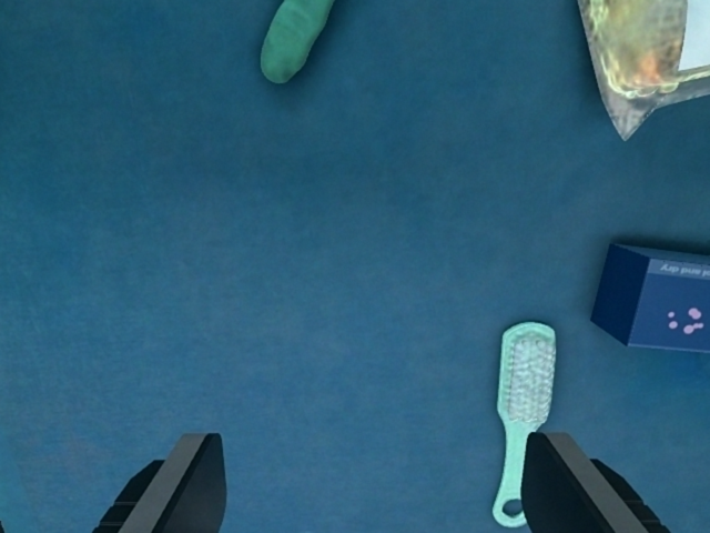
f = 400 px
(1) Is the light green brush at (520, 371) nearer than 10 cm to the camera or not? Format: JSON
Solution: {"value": false}
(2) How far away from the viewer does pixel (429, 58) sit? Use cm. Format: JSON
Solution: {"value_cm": 22.2}
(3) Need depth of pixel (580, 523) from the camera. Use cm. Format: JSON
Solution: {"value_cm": 6.6}
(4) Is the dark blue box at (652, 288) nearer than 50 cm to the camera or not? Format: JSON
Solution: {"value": true}
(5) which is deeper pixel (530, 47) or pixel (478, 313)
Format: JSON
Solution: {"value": "pixel (478, 313)"}
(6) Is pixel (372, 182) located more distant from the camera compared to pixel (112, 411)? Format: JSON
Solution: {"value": false}
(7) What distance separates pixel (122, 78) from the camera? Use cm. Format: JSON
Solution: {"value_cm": 22.2}
